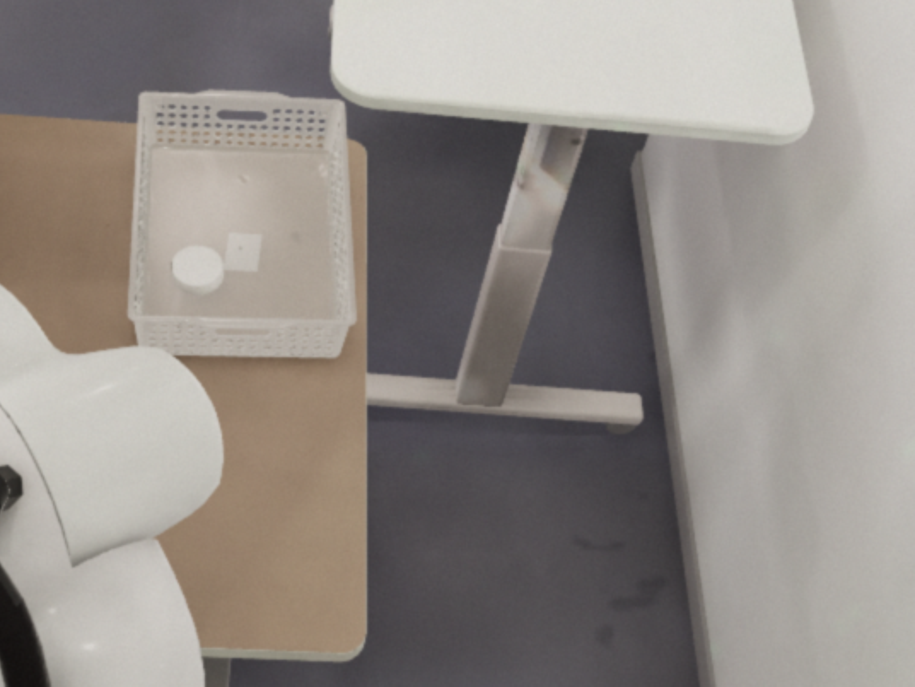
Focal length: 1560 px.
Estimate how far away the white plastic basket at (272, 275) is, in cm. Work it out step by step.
Actual size ≈ 21.3 cm
Edges: (131, 223), (351, 223)
Size in pixels = 351 - 131 = 220 px
Distance = focal length × actual size / size in pixels = 1560 × 21.3 / 220 = 151.0 cm
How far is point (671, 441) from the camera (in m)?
2.57
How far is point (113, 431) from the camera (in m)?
0.81
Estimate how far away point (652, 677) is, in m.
2.35
